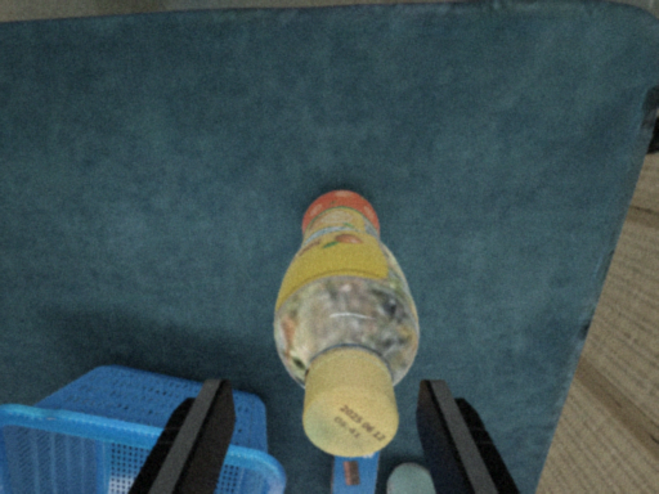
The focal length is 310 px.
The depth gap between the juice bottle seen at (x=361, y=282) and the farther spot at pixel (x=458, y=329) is 22.2 centimeters.
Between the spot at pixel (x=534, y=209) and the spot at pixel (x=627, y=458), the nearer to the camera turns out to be the spot at pixel (x=534, y=209).
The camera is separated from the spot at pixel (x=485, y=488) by 6.9 centimeters.
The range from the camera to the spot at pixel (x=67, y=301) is 34.1 centimeters.
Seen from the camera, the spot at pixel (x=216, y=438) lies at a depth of 9.0 centimeters.
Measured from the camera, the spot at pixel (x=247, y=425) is 32.3 centimeters away.
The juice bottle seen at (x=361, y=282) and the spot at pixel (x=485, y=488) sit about 7.0 centimeters from each other.
